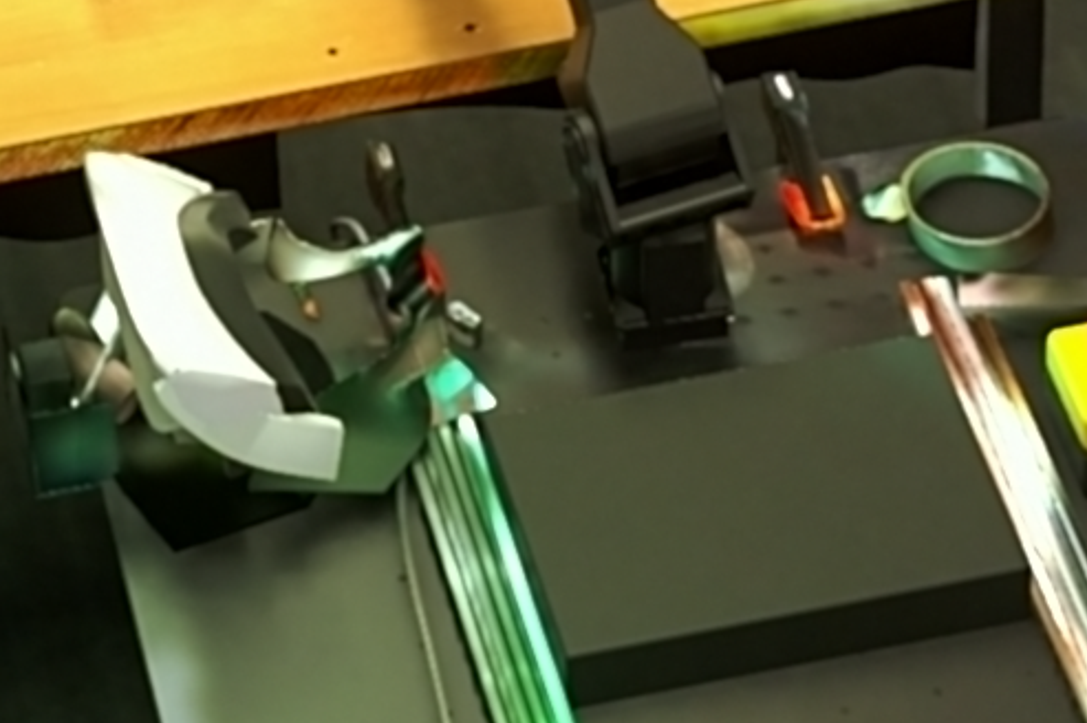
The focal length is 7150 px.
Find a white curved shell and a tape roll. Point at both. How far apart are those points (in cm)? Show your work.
White curved shell: pixel (148, 270), depth ≈ 372.7 cm
Tape roll: pixel (1032, 234), depth ≈ 395.4 cm
Gap across the image ≈ 49.2 cm
Depth gap = 395.4 − 372.7 = 22.7 cm
Straight-line distance = √(gap across the image² + depth gap²) = √(49.2² + 22.7²) = 54.2 cm
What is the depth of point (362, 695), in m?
3.745
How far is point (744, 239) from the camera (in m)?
3.990
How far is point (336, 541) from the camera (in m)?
3.832
